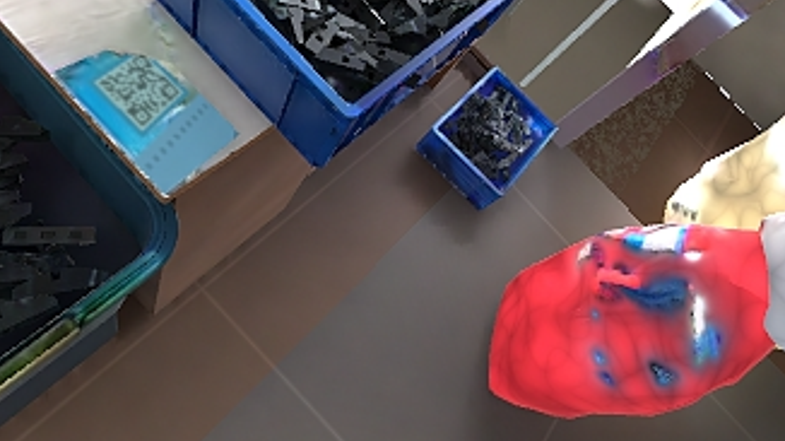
At what distance from the camera does the blue qr code card @ (167, 148) appear, in cm?
52.0
Set the gripper width for the blue qr code card @ (167, 148): how wide is it, in cm?
8.9
Need to know how long the blue qr code card @ (167, 148) is before moving on. In cm, please.
14.2
